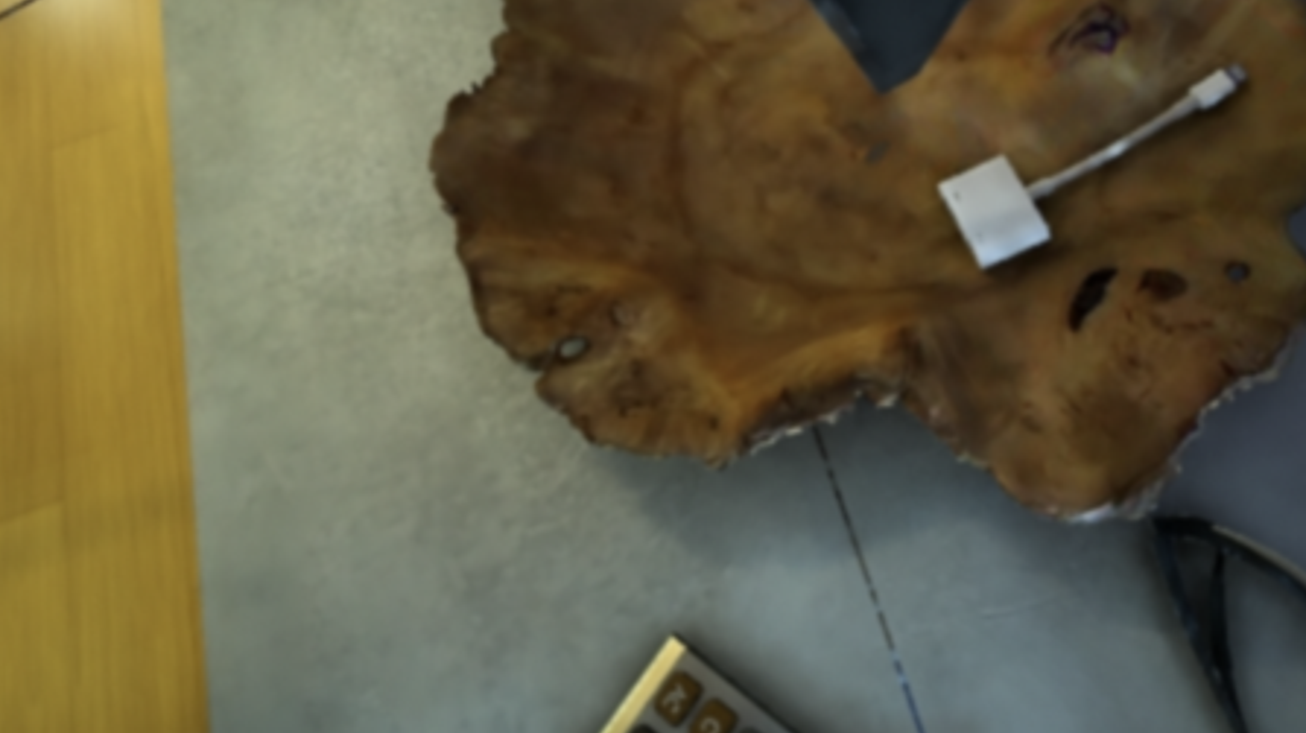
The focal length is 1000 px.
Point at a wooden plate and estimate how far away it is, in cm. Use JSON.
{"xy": [615, 106], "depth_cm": 38.9}
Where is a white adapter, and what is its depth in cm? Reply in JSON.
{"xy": [986, 226], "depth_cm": 35.6}
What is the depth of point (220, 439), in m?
0.374
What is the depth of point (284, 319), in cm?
39.2
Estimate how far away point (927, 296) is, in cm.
35.2
